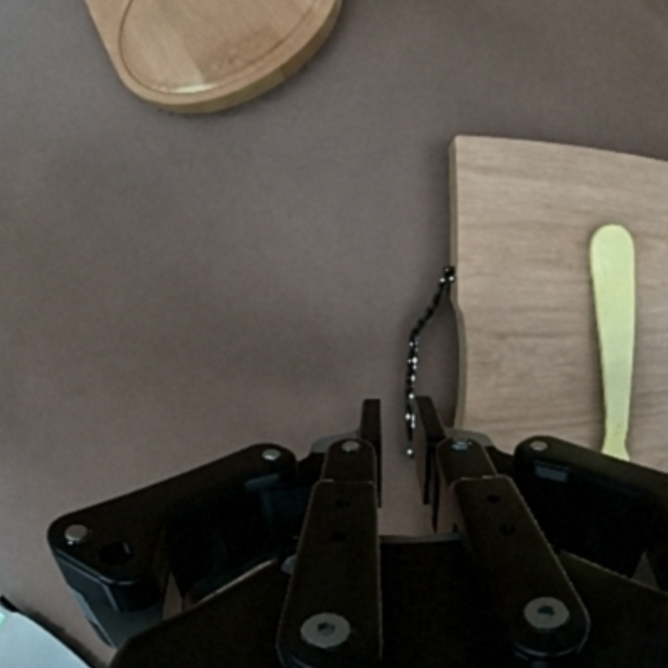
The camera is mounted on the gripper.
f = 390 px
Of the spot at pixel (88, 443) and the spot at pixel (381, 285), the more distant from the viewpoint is the spot at pixel (88, 443).
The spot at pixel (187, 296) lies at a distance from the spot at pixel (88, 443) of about 0.126 m.
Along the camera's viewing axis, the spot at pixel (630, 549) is 0.060 m out.
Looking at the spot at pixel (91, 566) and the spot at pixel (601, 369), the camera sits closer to the spot at pixel (91, 566).
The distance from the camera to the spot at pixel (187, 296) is 0.184 m.
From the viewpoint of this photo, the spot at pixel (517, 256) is 0.145 m away.
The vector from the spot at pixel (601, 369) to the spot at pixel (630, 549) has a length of 0.110 m.
